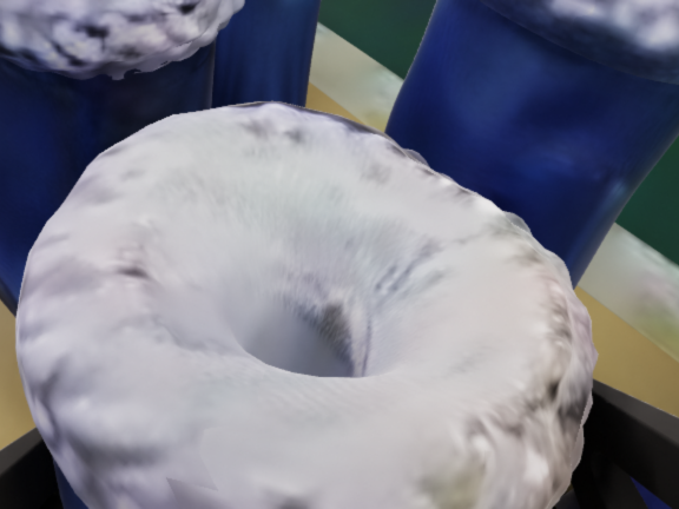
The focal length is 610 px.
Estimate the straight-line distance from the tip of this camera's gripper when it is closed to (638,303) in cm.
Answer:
20.2

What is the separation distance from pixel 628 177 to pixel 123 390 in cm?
13.7

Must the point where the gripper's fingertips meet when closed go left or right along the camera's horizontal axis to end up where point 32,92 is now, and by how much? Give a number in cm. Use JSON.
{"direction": "left", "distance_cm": 7.0}

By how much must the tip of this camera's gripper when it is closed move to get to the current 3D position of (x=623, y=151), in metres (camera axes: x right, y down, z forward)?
(0.070, -0.055, 0.032)

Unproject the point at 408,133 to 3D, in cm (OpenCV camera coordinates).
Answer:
(1.9, -3.4, 17.3)

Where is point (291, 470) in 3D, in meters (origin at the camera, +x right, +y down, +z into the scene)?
(-0.005, 0.022, 0.062)

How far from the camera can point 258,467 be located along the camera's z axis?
62 millimetres

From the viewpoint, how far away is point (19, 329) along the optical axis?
0.241 ft

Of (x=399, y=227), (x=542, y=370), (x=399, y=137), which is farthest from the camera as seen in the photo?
(x=399, y=137)

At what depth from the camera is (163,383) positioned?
0.223ft

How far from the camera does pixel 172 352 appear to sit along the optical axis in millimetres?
72

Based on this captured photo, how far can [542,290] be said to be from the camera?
94 millimetres

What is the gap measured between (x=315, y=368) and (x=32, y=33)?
91mm

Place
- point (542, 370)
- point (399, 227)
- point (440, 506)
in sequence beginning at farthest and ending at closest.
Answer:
point (399, 227) > point (542, 370) > point (440, 506)

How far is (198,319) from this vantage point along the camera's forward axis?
3.29 inches

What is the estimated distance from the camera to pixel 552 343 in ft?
0.273

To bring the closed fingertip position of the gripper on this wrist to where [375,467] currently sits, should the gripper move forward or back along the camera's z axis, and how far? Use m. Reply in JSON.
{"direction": "back", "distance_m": 0.053}

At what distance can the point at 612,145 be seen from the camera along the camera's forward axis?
0.147 m

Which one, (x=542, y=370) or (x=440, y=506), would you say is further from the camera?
(x=542, y=370)

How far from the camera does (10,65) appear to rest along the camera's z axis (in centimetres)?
14.0

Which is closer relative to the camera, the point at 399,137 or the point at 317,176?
the point at 317,176

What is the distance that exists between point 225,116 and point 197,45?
0.056 m

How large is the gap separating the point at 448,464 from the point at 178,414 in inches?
1.14

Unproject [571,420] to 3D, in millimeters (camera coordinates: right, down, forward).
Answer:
(31, 22, 84)

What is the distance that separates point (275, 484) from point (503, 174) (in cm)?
11.6

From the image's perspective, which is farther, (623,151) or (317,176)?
(623,151)

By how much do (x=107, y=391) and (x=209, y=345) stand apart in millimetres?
16
